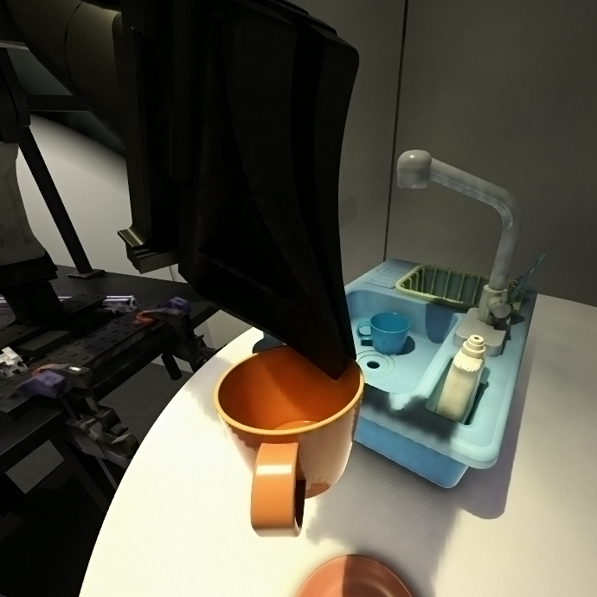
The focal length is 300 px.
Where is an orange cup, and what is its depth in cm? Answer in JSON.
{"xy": [267, 432], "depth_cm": 9.4}
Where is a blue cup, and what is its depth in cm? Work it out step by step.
Pixel: (386, 335)
Edge pixels: (359, 322), (405, 339)
Apparent size = √((405 − 359)² + (339 − 322)²) = 49 px
Real size ≈ 7.0 cm
Depth = focal length × real size / apparent size = 300 × 7.0 / 49 = 42.9 cm
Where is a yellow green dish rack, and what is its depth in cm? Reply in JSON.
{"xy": [481, 276], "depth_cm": 51.7}
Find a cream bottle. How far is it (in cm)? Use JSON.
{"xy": [457, 376], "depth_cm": 26.5}
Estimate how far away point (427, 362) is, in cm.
41.7
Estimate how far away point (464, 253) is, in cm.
101.9
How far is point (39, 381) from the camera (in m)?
0.375
